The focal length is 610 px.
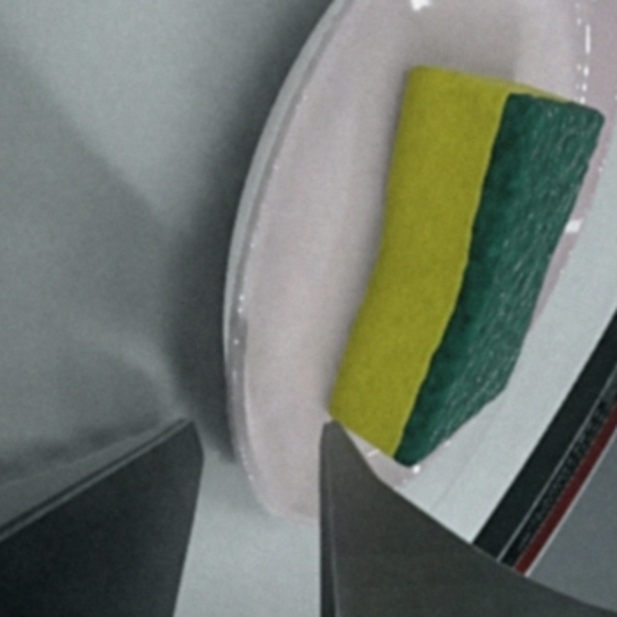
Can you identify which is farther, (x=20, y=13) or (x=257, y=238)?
(x=257, y=238)

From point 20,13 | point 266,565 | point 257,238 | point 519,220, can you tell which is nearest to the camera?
point 20,13

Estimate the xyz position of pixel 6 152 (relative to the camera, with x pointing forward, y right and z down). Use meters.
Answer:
(0.067, -0.037, -0.019)

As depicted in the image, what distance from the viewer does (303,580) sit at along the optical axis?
0.213 m

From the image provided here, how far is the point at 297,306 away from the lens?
0.405 ft

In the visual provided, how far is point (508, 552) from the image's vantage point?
1.288 m

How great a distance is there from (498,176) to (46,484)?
0.090m

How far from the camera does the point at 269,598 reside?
0.196m

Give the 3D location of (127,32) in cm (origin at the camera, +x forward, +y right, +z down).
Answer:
(7.2, -2.4, -3.6)

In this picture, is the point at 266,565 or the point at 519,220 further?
the point at 266,565

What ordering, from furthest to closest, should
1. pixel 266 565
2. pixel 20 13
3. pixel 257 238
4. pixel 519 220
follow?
pixel 266 565 → pixel 519 220 → pixel 257 238 → pixel 20 13

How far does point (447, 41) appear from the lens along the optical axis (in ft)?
0.393

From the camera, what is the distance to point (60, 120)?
0.232 feet

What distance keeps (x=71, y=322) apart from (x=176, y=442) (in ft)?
0.082

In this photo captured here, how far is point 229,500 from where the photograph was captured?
5.69 inches

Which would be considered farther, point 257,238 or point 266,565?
point 266,565

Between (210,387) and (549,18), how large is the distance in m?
0.136

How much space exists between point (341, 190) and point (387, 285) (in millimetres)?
28

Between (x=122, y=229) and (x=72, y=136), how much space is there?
0.057 feet

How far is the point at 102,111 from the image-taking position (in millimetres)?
75

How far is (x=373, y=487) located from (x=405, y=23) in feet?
0.286

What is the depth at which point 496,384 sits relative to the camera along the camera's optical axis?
162 mm

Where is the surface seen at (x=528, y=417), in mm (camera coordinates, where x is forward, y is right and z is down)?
(419, 160, 79)
